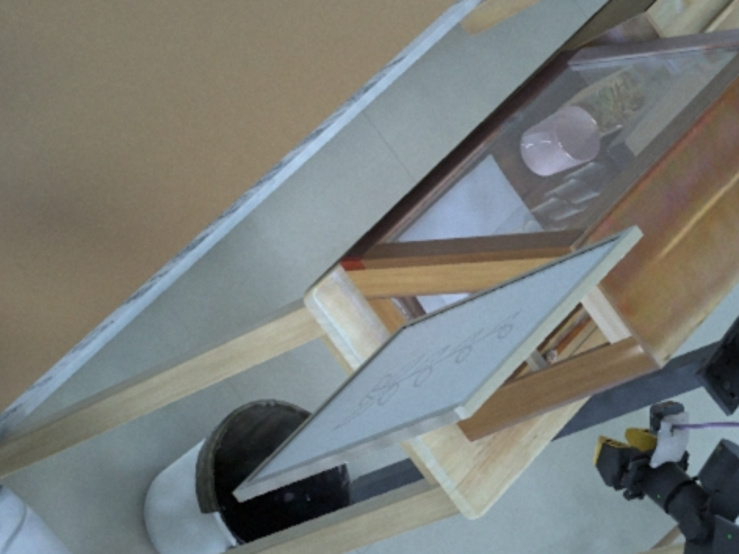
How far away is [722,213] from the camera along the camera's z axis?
158.27 inches

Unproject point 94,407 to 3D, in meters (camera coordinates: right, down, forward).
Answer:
(-0.411, 0.196, 4.594)

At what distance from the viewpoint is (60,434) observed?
184.68 inches

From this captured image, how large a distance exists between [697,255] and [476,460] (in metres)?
0.454

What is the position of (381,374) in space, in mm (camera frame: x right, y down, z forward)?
(13, 107, 3359)

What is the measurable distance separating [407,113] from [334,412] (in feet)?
7.612

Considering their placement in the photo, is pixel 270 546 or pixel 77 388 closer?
pixel 270 546

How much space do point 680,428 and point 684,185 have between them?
12.49 inches

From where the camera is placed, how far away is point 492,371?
9.940ft

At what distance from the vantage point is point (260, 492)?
3288 millimetres

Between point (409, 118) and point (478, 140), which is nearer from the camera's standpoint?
point (478, 140)

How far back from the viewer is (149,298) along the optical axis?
16.655 feet

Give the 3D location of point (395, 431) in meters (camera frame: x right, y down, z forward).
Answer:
(0.026, 0.155, 3.079)

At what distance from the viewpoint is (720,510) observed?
3.936m

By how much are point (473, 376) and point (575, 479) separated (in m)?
2.576

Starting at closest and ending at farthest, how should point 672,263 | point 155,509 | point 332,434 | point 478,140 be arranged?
point 332,434, point 672,263, point 478,140, point 155,509

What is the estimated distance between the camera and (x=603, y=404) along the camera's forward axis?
475.8 cm

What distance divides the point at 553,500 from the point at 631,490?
5.162 feet

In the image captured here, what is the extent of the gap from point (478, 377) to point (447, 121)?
8.686 ft

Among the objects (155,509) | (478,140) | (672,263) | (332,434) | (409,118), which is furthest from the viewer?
(409,118)

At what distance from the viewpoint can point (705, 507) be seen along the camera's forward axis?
12.882ft

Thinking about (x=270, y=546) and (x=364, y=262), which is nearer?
(x=364, y=262)

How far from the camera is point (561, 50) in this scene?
449.8cm
